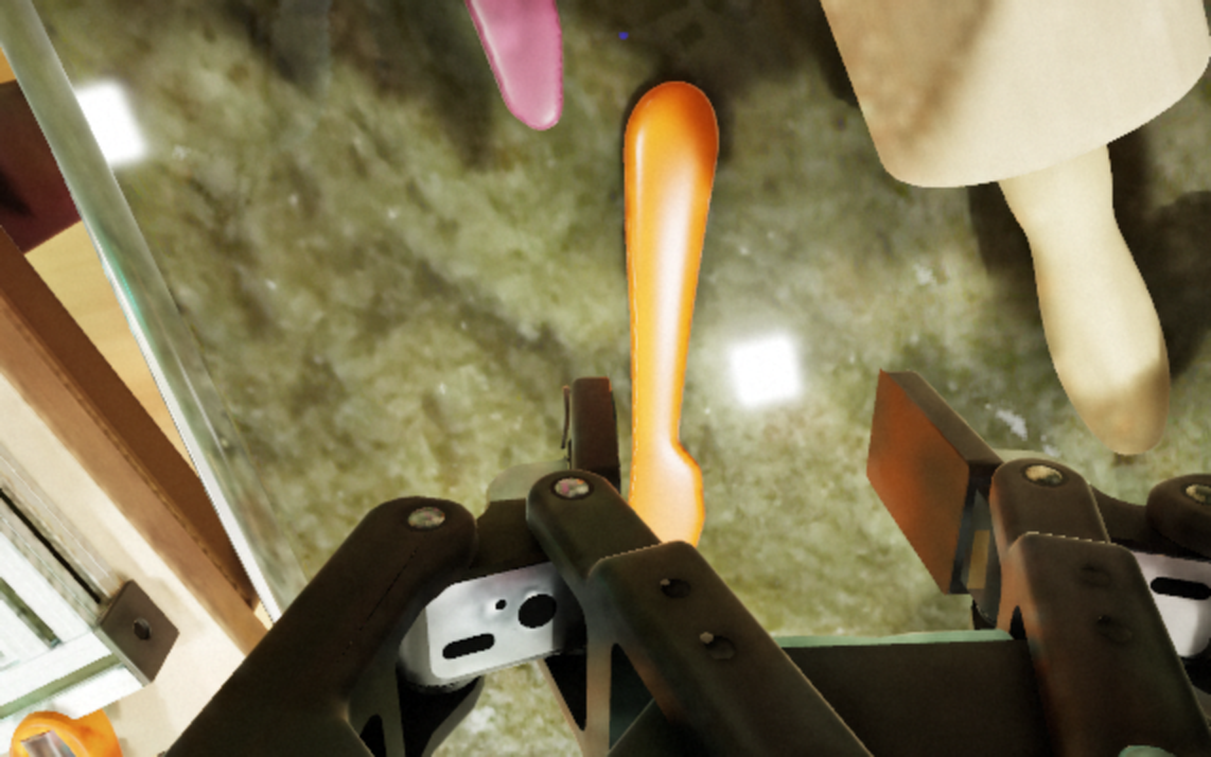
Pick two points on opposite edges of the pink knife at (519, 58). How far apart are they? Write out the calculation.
Actual span ≈ 1.7 cm
Opposite edges: (492, 70), (561, 42)
Span in pixels = √((561 - 492)² + (70 - 42)²) = 74 px
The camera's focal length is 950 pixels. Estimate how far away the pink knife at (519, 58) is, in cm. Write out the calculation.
Depth = focal length · actual span / span in pixels = 950 · 1.7 / 74 = 21.8 cm
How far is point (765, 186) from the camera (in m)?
0.234
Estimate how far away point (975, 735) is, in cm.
8.5
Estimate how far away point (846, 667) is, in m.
0.094
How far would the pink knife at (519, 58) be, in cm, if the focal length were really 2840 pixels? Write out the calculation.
Depth = focal length · actual span / span in pixels = 2840 · 1.7 / 74 = 65.2 cm
